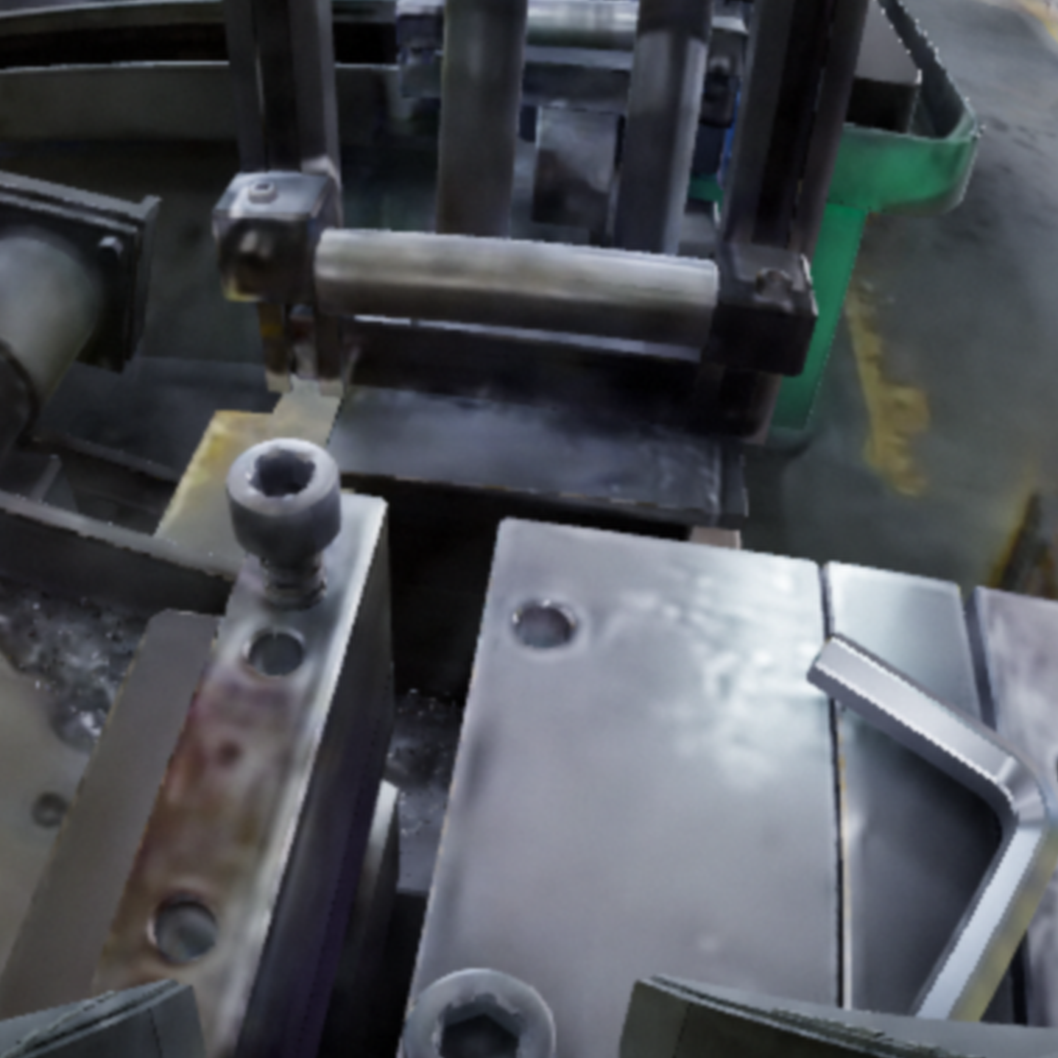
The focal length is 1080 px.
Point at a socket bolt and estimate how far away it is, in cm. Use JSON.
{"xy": [484, 1053], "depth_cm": 11.0}
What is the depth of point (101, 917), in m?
0.170
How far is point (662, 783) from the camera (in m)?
0.143
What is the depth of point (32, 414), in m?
0.773
